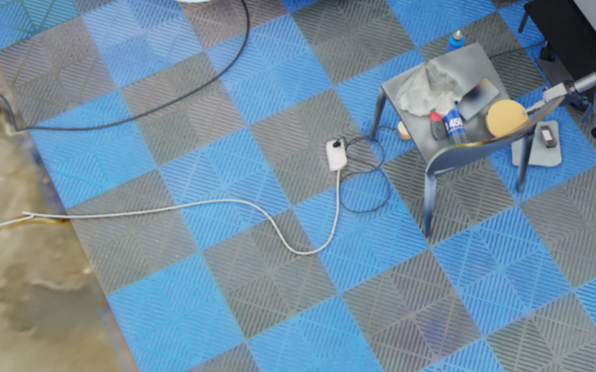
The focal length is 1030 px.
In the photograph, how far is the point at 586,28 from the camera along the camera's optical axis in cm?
400.7

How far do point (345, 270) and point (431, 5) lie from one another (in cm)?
125.3

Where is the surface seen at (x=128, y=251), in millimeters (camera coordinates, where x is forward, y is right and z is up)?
(3995, -656, -254)

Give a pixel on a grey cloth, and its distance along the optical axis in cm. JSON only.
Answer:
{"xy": [412, 94], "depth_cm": 370.8}

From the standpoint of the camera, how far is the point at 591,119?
13.841 ft

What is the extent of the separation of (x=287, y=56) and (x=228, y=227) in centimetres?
79.8

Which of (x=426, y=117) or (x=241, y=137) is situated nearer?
(x=426, y=117)

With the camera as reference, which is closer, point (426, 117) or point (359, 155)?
point (426, 117)

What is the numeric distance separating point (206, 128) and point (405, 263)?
0.975m

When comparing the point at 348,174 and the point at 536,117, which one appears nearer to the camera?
the point at 536,117

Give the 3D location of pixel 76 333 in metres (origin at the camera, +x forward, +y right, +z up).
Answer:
(3.889, -0.836, -0.557)

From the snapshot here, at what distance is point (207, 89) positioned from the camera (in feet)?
13.999

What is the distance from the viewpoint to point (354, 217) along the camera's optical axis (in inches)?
159.44

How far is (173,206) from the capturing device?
4.060 meters

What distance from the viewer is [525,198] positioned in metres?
4.082

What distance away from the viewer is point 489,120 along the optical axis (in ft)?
12.197

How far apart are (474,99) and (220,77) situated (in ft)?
3.650

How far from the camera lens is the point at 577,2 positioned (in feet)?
12.478

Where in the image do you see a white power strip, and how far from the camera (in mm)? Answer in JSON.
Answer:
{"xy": [338, 151], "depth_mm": 4123}

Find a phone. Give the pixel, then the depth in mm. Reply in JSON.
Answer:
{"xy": [476, 99], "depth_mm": 3746}
